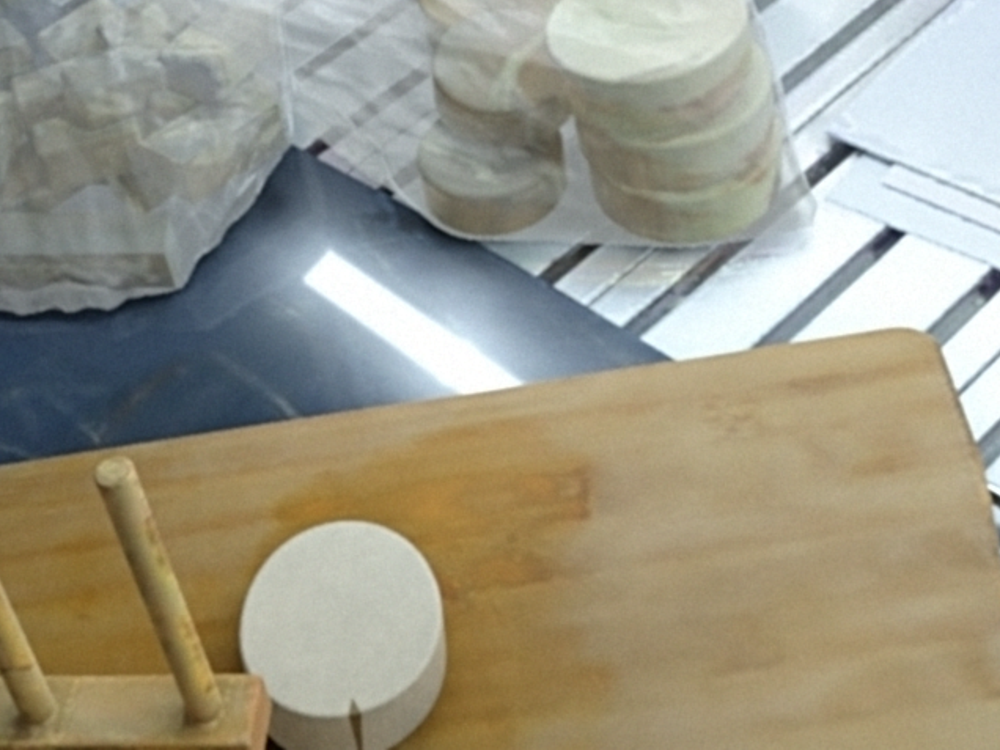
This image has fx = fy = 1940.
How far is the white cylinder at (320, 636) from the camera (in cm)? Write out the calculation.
True size ~ 5.7 cm
Endpoints: (240, 636), (444, 636)
Size in the image = 444 - 240 = 204 px
Distance from the camera = focal length * true size / size in the image = 1940 * 5.7 / 204 = 54.2 cm
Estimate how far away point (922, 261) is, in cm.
66.6
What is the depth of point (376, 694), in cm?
52.1
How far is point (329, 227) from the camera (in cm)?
71.6
